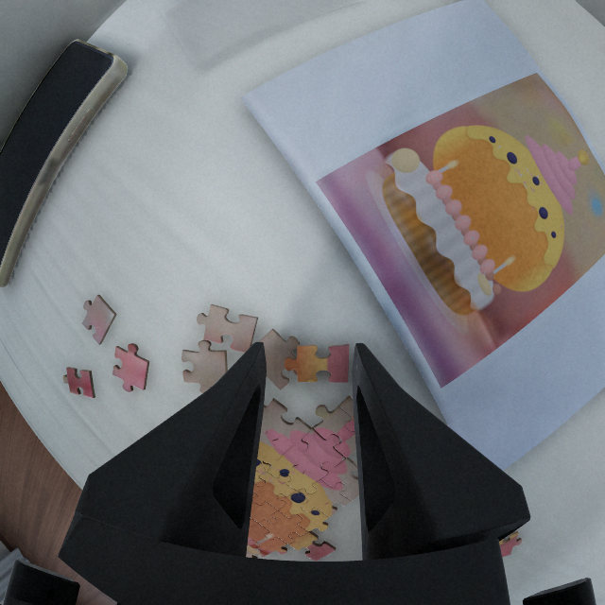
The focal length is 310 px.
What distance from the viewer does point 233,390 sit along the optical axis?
7.4 cm

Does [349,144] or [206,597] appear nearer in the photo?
[206,597]

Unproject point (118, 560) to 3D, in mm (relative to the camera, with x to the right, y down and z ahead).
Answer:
(-28, 39, 30)

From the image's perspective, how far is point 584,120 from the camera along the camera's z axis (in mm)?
98

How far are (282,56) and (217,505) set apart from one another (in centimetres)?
17.3

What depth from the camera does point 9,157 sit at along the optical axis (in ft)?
0.421

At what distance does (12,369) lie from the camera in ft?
0.493

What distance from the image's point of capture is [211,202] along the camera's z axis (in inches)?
4.92

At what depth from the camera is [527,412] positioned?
0.359ft

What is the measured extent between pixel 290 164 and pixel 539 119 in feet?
0.406

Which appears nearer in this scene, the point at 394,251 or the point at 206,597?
the point at 206,597

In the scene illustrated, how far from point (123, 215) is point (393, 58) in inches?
5.81

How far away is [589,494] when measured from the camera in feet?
0.355

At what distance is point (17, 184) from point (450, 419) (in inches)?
10.55

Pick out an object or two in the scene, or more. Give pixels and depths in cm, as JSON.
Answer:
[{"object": "black smartphone", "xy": [46, 111], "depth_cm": 12.2}]

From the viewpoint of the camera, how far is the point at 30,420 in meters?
0.151

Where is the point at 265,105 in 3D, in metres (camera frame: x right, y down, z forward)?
(-0.016, -0.084, 0.115)

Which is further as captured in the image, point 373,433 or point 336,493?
point 336,493
